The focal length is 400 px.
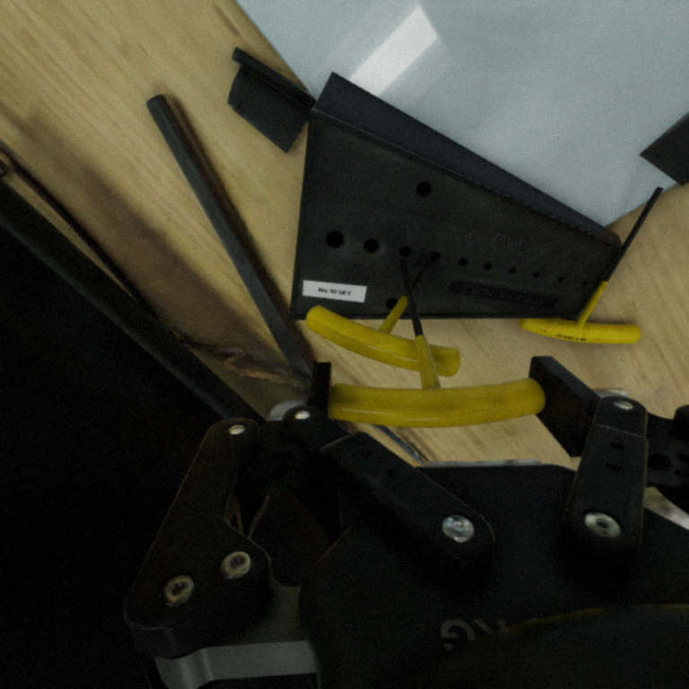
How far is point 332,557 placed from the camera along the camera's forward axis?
2.93 inches

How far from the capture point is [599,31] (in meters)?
0.198

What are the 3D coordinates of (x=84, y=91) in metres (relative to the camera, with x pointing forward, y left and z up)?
(0.265, 0.174, 0.170)

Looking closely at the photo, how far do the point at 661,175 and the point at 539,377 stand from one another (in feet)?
0.562

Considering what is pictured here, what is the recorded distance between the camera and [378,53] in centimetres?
22.0

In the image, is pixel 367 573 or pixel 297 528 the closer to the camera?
pixel 367 573

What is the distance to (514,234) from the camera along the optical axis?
0.237 meters

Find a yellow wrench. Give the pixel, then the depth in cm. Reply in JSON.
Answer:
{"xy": [508, 396], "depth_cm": 14.3}

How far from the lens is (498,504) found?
85 mm

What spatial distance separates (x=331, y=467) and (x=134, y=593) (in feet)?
0.147

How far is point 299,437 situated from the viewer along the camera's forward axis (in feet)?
0.352

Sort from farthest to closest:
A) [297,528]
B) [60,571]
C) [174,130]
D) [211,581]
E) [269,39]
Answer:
[297,528] → [174,130] → [269,39] → [60,571] → [211,581]

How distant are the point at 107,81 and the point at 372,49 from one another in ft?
0.576

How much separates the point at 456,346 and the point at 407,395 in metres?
0.191

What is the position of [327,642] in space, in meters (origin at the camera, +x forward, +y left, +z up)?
(0.061, 0.003, -0.046)

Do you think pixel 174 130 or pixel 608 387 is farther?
pixel 608 387

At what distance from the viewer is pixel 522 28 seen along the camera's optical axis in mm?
202

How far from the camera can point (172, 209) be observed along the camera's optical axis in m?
0.302
